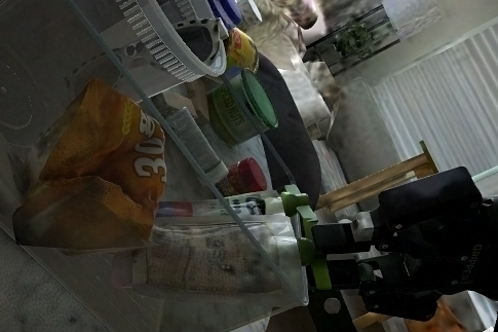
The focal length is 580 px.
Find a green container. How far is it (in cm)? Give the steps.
Position in the image: (250, 77)
Opposite edges: (244, 68), (274, 128)
Span in pixels = √((274 - 244)² + (128 - 68)²) = 67 px
Physical span ≈ 8.7 cm
Distance = focal length × physical span / span in pixels = 580 × 8.7 / 67 = 75.3 cm
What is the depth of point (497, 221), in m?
0.380
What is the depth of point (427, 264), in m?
0.400
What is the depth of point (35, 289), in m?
0.345
